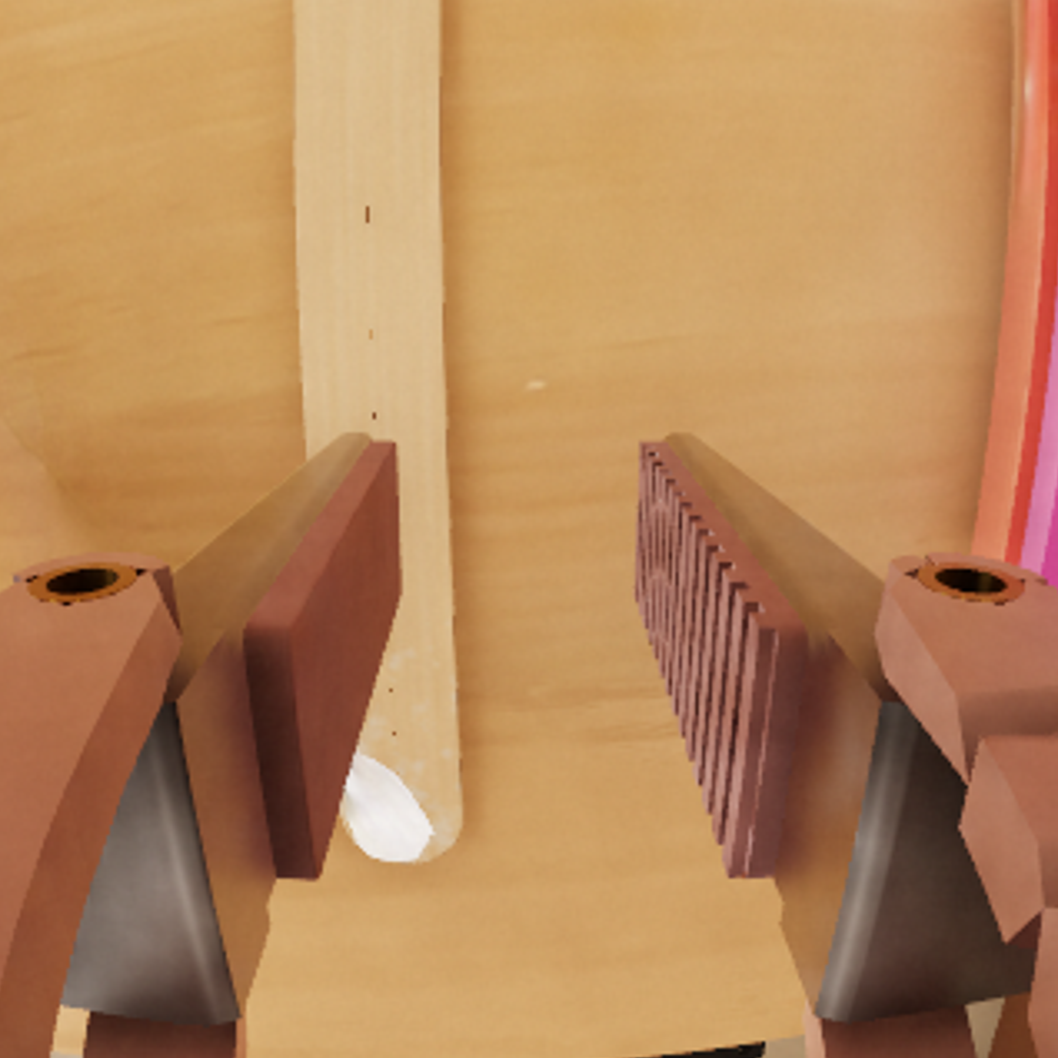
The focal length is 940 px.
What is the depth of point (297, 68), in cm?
14.9
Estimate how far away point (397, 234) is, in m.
0.157
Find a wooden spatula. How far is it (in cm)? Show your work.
Location: (370, 194)
Opposite edges: (299, 353), (445, 349)
Size in the image = √((445 − 299)² + (353 − 349)²) = 146 px
Physical size ≈ 2.6 cm
Depth = focal length × physical size ÷ size in the image = 940 × 2.6 ÷ 146 = 16.7 cm
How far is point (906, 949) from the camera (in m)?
0.047
